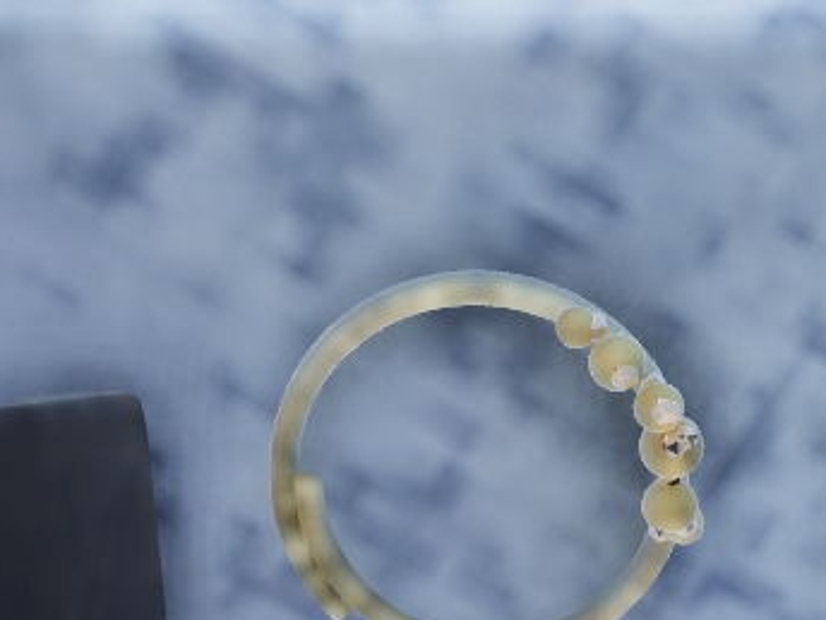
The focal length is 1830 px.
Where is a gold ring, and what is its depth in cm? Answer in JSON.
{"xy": [306, 549], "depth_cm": 9.7}
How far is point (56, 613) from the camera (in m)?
0.072
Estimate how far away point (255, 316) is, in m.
0.094
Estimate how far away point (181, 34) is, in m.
0.089
